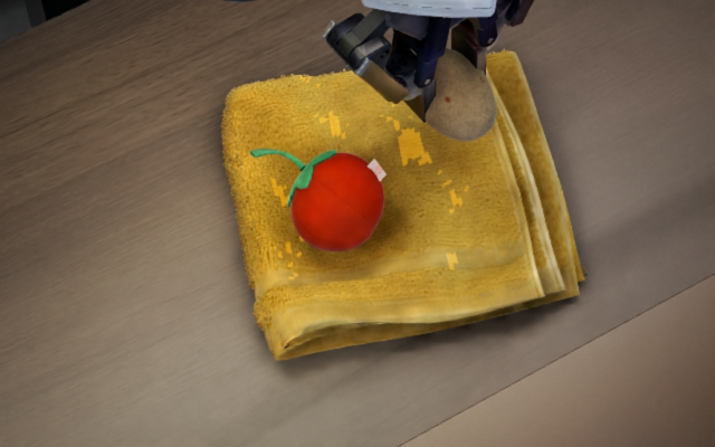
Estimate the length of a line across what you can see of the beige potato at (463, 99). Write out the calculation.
True size ≈ 4.2 cm
Endpoints: (455, 139), (472, 64)
Size in pixels = sqrt((472 - 455)^2 + (139 - 64)^2) = 77 px
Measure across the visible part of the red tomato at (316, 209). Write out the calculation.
True size ≈ 5.0 cm
Endpoints: (316, 247), (318, 155)
Size in pixels = sqrt((318 - 316)^2 + (247 - 155)^2) = 92 px
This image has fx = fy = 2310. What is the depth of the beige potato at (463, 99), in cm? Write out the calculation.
Depth = focal length * true size / size in pixels = 2310 * 4.2 / 77 = 126.0 cm
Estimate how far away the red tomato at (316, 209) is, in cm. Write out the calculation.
Depth = focal length * true size / size in pixels = 2310 * 5.0 / 92 = 125.5 cm
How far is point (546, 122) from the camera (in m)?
1.327
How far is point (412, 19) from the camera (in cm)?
117.8
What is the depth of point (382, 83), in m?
1.196
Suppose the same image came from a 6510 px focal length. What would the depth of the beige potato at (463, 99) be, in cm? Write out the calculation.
Depth = focal length * true size / size in pixels = 6510 * 4.2 / 77 = 355.1 cm
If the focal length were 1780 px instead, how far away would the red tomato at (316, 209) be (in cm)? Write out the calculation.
Depth = focal length * true size / size in pixels = 1780 * 5.0 / 92 = 96.7 cm
